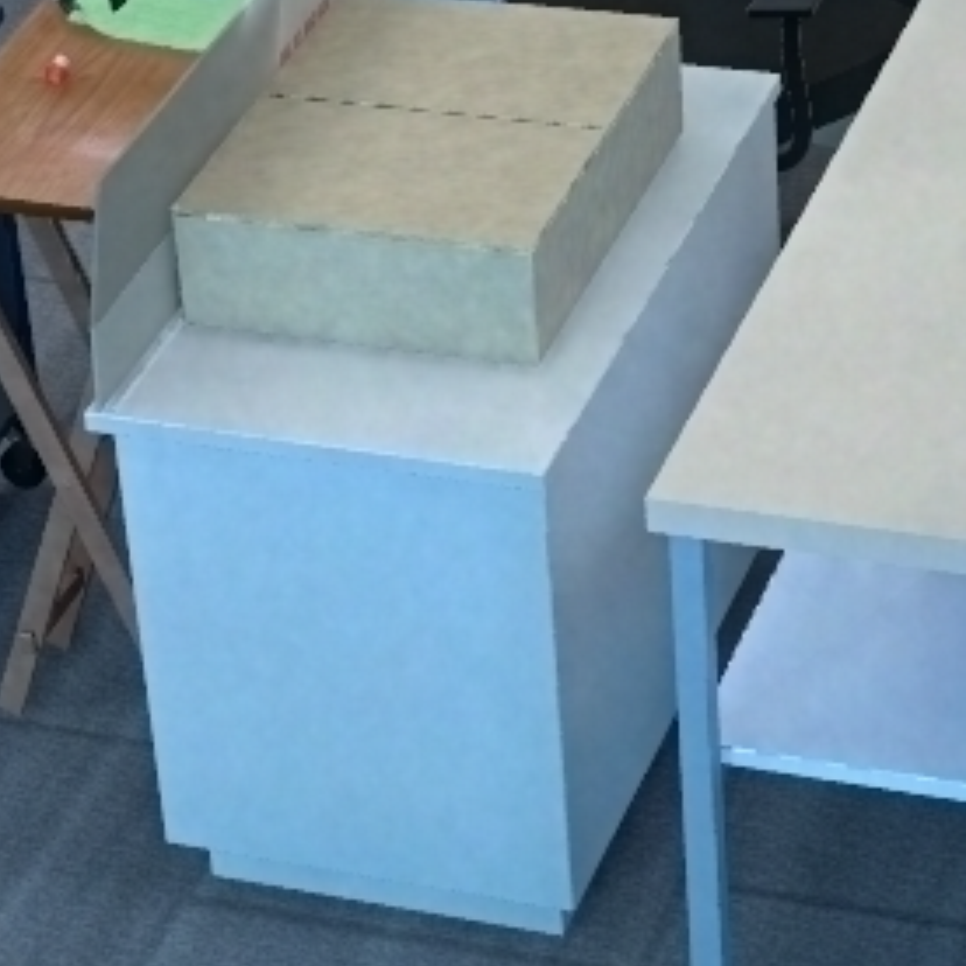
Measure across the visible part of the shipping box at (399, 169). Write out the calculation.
Real span ≈ 44.5 cm
Opposite edges: (217, 149), (640, 196)
Span in the image = √((640 − 217)² + (196 − 149)²) = 426 px
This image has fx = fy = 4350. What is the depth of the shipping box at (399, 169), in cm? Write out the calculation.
Depth = focal length × real span ÷ span in the image = 4350 × 44.5 ÷ 426 = 454.4 cm
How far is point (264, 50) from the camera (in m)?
4.534
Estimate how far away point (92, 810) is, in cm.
473.0
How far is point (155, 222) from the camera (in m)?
4.337
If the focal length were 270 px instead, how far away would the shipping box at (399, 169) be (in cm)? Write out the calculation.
Depth = focal length × real span ÷ span in the image = 270 × 44.5 ÷ 426 = 28.2 cm
